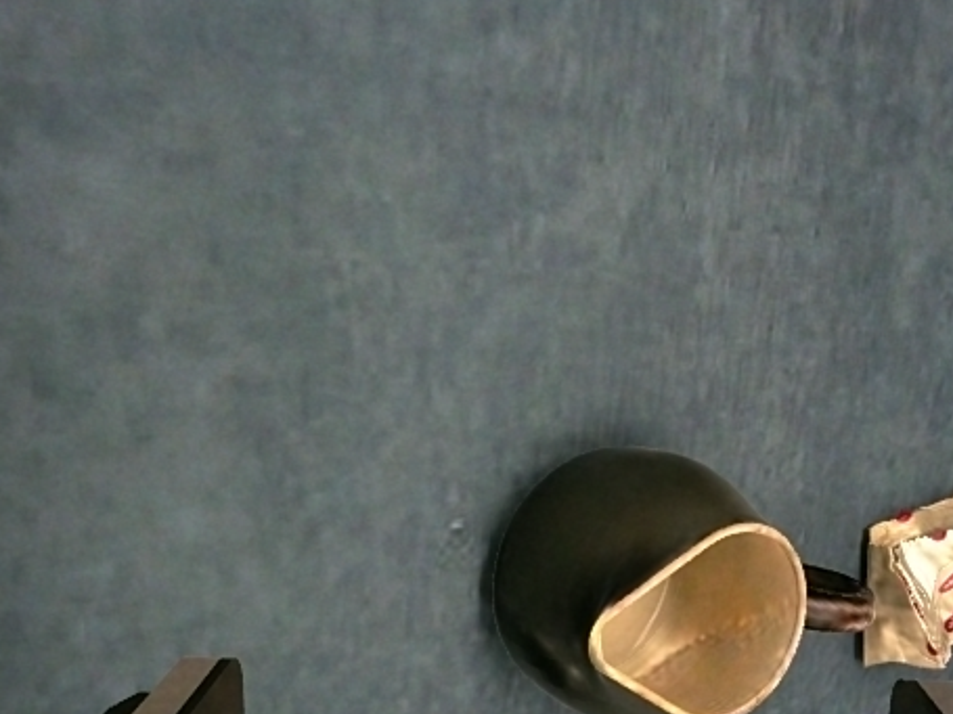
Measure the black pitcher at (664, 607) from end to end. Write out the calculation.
Real size ≈ 9.5 cm
Edges: (522, 500), (772, 689)
Apparent size = √((772 - 522)² + (689 - 500)²) = 313 px
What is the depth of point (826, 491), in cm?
43.6
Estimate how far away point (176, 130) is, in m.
0.276
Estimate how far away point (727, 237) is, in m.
0.381
